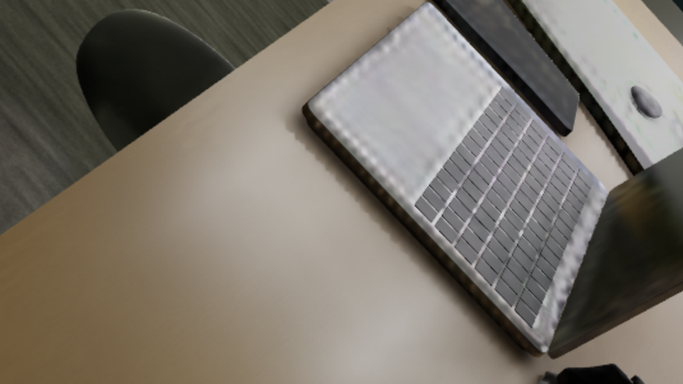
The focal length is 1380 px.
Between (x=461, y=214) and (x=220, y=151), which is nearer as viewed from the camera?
(x=220, y=151)

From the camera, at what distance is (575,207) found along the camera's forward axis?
104.8 cm

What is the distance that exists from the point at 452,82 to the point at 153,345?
1.565ft

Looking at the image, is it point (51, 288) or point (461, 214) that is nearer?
point (51, 288)

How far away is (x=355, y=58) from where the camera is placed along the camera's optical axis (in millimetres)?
972

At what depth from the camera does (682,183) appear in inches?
39.39

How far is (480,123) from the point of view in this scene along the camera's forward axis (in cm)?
102.4

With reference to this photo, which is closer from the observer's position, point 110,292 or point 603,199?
point 110,292

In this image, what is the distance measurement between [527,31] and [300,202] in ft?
1.83

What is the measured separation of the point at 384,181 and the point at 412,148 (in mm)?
67

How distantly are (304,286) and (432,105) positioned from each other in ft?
0.93

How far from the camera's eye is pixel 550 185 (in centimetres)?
104.2

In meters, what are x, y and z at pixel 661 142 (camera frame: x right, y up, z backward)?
(0.307, 0.048, -1.312)

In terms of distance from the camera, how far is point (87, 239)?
2.081ft

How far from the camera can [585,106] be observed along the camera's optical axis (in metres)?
1.26

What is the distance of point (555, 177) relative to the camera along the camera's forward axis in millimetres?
1060

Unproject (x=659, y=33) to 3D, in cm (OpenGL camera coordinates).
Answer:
(38.0, 18.9, -163.2)
